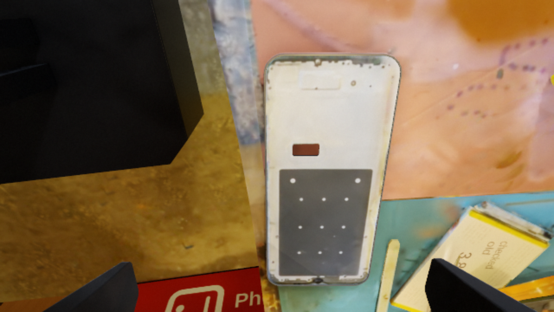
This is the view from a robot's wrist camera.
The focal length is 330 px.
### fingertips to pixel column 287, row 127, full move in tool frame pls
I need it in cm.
0.5 centimeters right, 1.8 centimeters up, 8.6 centimeters forward

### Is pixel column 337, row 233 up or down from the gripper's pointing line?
down

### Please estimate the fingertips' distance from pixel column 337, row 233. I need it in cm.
10.7 centimeters

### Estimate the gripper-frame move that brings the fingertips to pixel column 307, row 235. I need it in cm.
1.9 centimeters right, 5.4 centimeters down, 8.6 centimeters forward

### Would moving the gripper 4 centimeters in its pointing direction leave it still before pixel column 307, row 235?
yes

